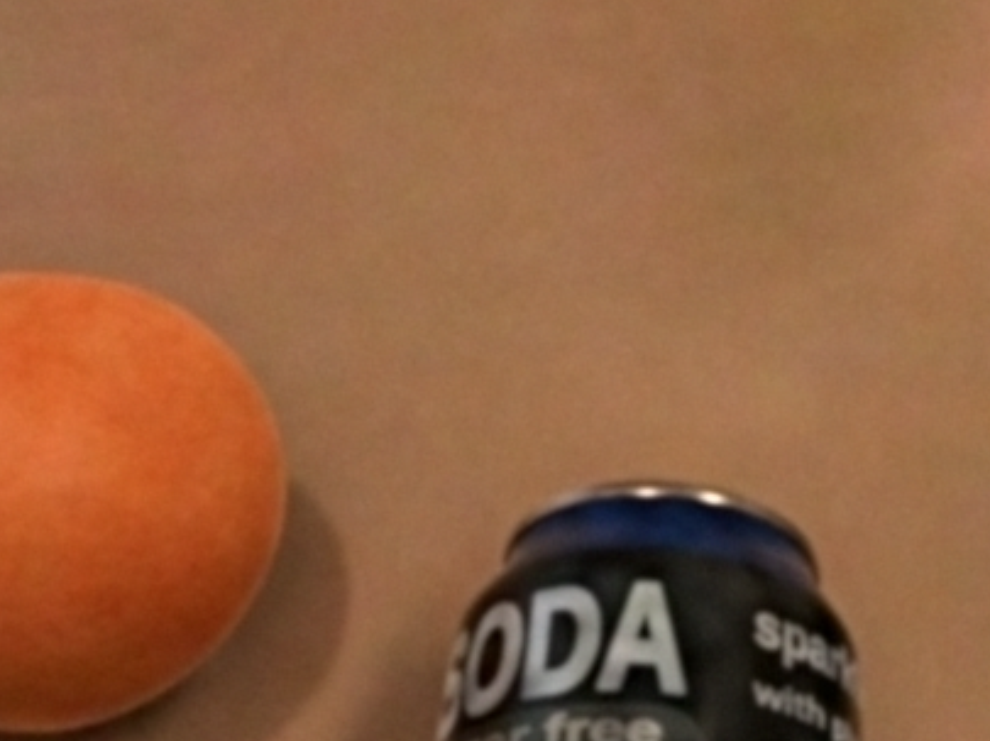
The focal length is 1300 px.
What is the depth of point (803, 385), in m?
0.294
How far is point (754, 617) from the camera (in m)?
0.187
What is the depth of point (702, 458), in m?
0.280
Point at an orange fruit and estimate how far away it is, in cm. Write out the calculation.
Position in the image: (94, 446)
Edge pixels: (24, 273), (24, 731)
Span in pixels = 731 - 273 = 458 px
Actual span: about 7.3 cm
Distance = focal length * actual span / span in pixels = 1300 * 7.3 / 458 = 20.7 cm
